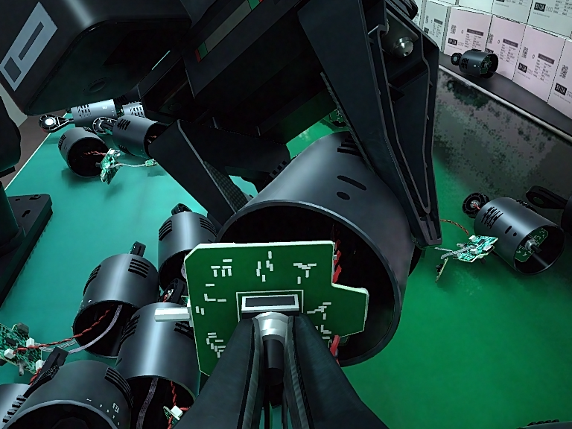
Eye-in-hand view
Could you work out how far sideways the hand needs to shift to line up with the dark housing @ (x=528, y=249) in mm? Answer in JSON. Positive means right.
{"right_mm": 253}

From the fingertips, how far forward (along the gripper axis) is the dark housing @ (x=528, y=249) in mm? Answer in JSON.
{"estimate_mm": 277}

